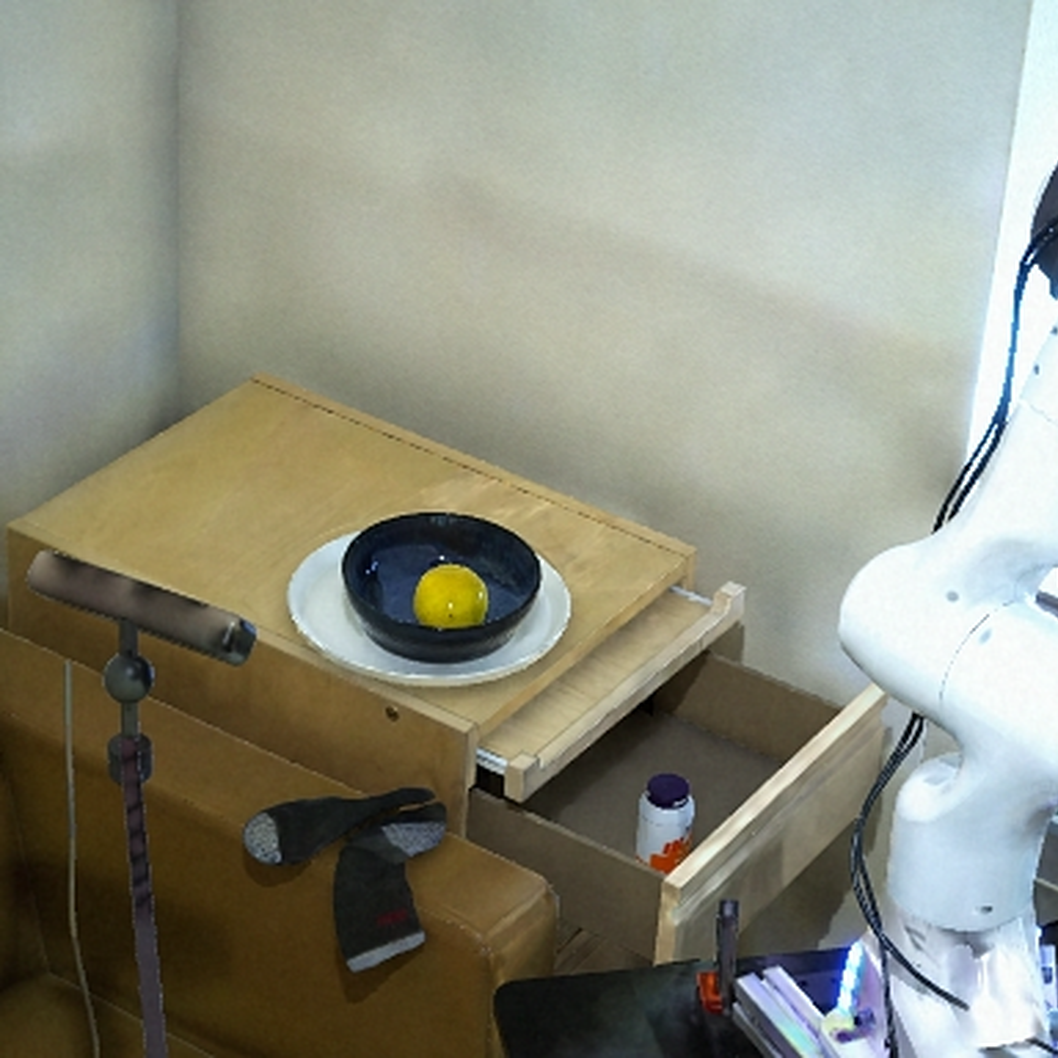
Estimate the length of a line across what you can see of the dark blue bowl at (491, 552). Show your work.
Real span ≈ 17.9 cm
Edges: (345, 588), (539, 588)
Apparent span = 539 - 345 = 194 px
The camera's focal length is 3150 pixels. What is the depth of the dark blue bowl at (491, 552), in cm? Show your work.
Depth = focal length · real span / apparent span = 3150 · 17.9 / 194 = 290.6 cm
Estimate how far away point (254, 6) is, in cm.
324.3
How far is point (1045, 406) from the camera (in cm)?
213.9
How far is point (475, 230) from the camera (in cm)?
321.3
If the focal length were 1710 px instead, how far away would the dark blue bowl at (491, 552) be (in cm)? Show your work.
Depth = focal length · real span / apparent span = 1710 · 17.9 / 194 = 157.8 cm
